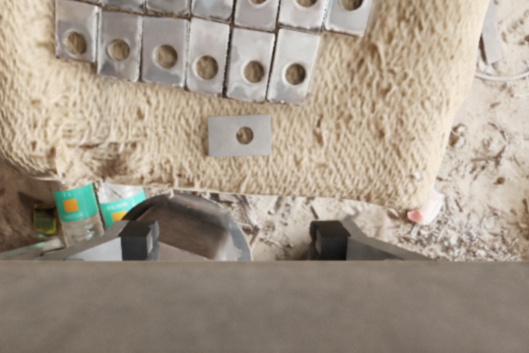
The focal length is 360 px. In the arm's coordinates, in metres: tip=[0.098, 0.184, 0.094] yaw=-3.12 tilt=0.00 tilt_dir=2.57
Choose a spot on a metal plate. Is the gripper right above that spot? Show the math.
Metal plate: at (224, 125)
Going straight down, the gripper lands at: (233, 174)
Error right in the image ~ -0.004 m
Error up in the image ~ 0.031 m
Image right, in the arm's axes = (cos(yaw), sin(yaw)) = (cos(-3.12), sin(-3.12)) = (-1.000, -0.022)
Image up, in the arm's axes = (-sin(yaw), cos(yaw)) = (0.022, -1.000)
Move = error right * image right + error up * image up = -0.004 * (-1.000, -0.022) + 0.031 * (0.022, -1.000) = (0.005, -0.031) m
Goal = tip + move = (0.098, 0.184) + (0.005, -0.031) = (0.103, 0.153) m
Distance to move = sqrt(0.005**2 + (-0.031)**2) = 0.031 m
Lined up (within 0.02 m)? 0.031 >= 0.02, so no
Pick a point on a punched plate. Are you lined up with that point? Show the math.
Punched plate: at (300, 17)
Going straight down, the gripper lands at: (233, 174)
Error right in the image ~ 0.038 m
Error up in the image ~ 0.091 m
Image right, in the arm's axes = (cos(yaw), sin(yaw)) = (cos(-3.12), sin(-3.12)) = (-1.000, -0.022)
Image up, in the arm's axes = (-sin(yaw), cos(yaw)) = (0.022, -1.000)
Move = error right * image right + error up * image up = 0.038 * (-1.000, -0.022) + 0.091 * (0.022, -1.000) = (-0.036, -0.092) m
Goal = tip + move = (0.098, 0.184) + (-0.036, -0.092) = (0.062, 0.092) m
Distance to move = sqrt((-0.036)**2 + (-0.092)**2) = 0.099 m
Lined up (within 0.02 m)? 0.099 >= 0.02, so no
